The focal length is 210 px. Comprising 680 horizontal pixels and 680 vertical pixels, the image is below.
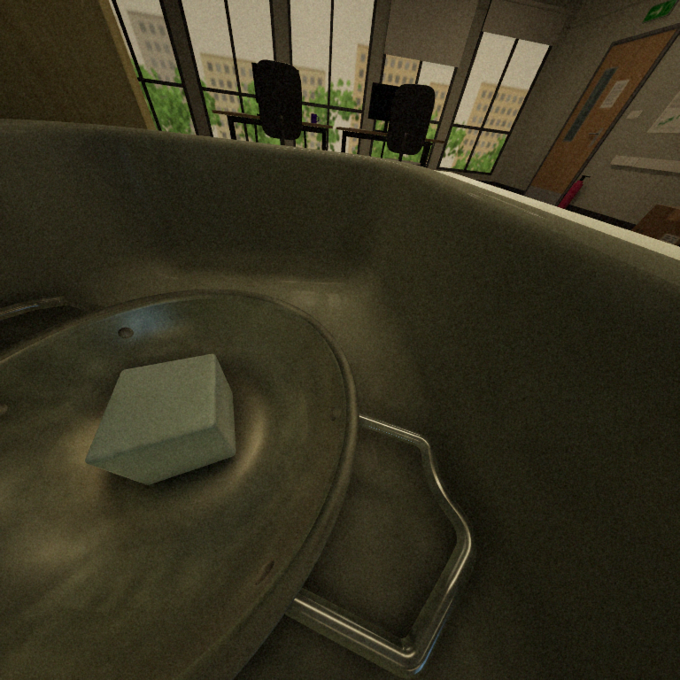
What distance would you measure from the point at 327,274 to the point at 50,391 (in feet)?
0.435

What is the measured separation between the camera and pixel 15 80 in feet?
0.352

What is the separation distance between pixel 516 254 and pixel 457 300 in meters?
0.018

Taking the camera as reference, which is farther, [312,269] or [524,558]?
[312,269]

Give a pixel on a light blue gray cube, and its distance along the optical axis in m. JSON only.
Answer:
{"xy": [167, 425], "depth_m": 0.050}

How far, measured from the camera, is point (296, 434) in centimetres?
7.1

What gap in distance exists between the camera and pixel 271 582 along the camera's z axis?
0.112 feet

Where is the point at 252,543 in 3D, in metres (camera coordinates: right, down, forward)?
(-0.020, 0.047, 0.049)

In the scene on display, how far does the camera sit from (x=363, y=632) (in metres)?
0.031

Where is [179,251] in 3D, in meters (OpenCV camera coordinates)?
(-0.104, -0.057, 0.137)

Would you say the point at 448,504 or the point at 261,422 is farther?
the point at 261,422

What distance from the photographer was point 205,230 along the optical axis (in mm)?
133

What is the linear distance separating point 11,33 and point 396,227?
0.656ft

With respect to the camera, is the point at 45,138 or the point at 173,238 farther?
the point at 173,238

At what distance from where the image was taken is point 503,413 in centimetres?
4.6

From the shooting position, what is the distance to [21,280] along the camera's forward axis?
7.8 cm

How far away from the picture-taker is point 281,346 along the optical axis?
88 mm

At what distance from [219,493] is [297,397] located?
35 millimetres
